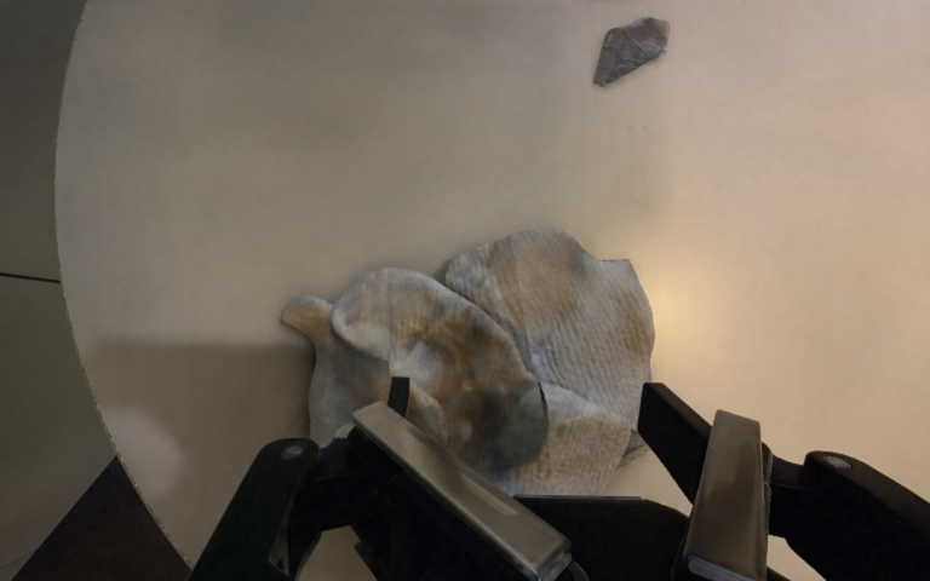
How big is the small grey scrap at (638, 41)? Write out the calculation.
Physical size ≈ 6.4 cm
Edge pixels: (598, 62), (669, 26)
Size in pixels = √((669 − 598)² + (62 − 26)²) = 80 px
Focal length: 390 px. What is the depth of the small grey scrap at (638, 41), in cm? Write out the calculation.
Depth = focal length × physical size ÷ size in pixels = 390 × 6.4 ÷ 80 = 31.2 cm
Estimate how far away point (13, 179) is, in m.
0.577
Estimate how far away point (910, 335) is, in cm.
28.0
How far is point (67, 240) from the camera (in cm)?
28.3
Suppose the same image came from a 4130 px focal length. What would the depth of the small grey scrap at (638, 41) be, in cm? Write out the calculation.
Depth = focal length × physical size ÷ size in pixels = 4130 × 6.4 ÷ 80 = 330.4 cm
